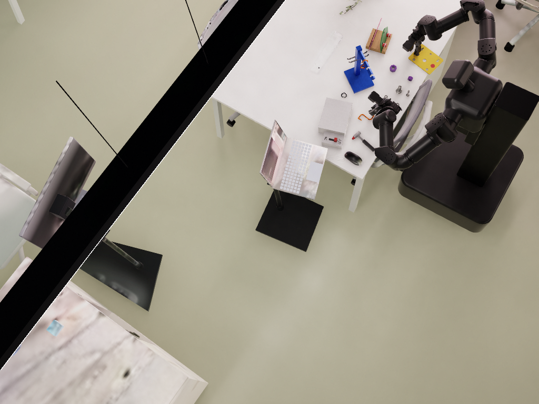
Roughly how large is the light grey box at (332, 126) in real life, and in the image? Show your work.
Physical size ≈ 28.0 cm
Edge pixels: (327, 146), (339, 100)
Size in pixels = √((339 - 327)² + (146 - 100)²) = 48 px
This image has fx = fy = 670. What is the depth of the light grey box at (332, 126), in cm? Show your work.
Distance = focal length × physical size / size in pixels = 670 × 28.0 / 48 = 390.8 cm
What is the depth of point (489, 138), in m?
3.602
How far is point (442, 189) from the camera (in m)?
4.233
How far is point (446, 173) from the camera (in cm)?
426.1
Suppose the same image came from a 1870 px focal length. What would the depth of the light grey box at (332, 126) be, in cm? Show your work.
Distance = focal length × physical size / size in pixels = 1870 × 28.0 / 48 = 1090.8 cm
